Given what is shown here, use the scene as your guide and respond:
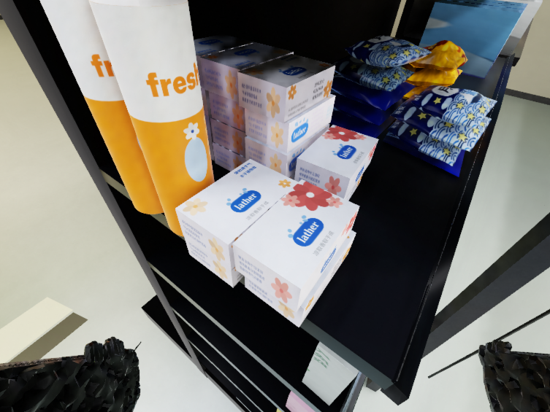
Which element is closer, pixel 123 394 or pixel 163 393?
pixel 123 394

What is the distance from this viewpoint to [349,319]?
227 millimetres

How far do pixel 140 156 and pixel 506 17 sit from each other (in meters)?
0.90

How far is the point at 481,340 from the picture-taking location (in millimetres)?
1308

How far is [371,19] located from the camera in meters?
0.86

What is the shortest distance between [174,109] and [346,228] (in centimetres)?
16.3

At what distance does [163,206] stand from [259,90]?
14.8 centimetres

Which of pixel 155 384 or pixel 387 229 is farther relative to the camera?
pixel 155 384

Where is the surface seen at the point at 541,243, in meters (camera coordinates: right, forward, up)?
(0.445, 0.435, -0.062)

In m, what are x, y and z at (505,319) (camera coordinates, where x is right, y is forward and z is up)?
(1.233, 1.393, -0.605)

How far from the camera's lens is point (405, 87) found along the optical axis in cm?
43.2

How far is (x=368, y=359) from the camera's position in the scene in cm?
20.5

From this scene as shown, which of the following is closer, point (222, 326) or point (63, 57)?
point (63, 57)

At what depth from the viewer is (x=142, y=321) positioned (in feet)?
4.26

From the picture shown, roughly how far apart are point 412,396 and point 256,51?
1.43m

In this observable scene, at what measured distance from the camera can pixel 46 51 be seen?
0.27 m

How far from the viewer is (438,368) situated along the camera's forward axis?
1207 mm
